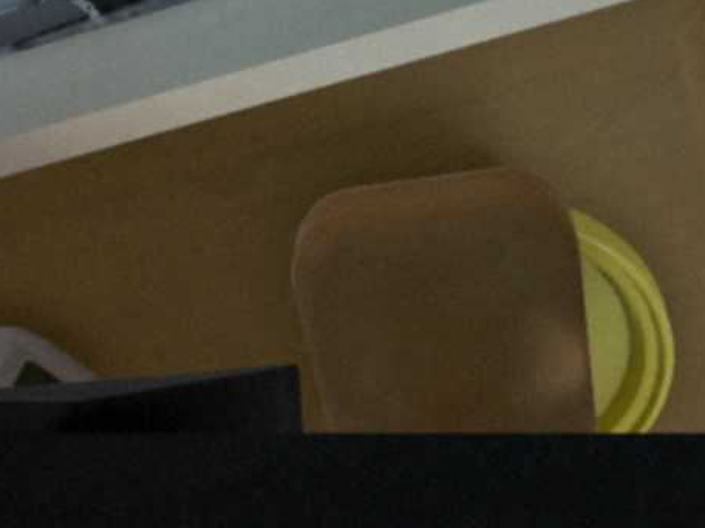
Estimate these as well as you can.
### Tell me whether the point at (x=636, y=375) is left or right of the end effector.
Right

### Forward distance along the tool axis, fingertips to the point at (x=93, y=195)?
36 mm

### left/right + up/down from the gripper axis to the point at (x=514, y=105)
Right by 1 mm, up by 37 mm

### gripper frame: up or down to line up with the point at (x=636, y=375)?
Down

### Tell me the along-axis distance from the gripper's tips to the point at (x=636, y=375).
39 mm

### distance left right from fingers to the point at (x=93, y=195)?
Left by 68 mm

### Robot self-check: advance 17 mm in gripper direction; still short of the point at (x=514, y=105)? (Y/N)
Y

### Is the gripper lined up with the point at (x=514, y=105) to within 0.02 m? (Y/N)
N

